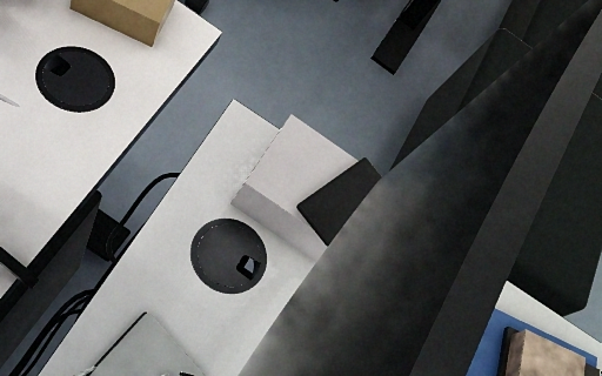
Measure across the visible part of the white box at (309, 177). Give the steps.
Physical size: about 12.9 cm
Opposite edges: (273, 232), (333, 143)
Size in the image = sqrt((333 - 273)^2 + (232 - 143)^2) = 107 px
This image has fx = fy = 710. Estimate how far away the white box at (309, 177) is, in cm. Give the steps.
Depth = focal length * physical size / size in the image = 710 * 12.9 / 107 = 85.6 cm
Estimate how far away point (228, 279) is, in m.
0.800
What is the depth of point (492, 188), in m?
0.344
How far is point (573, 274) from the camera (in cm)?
153.6
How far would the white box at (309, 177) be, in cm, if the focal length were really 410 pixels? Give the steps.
Depth = focal length * physical size / size in the image = 410 * 12.9 / 107 = 49.4 cm
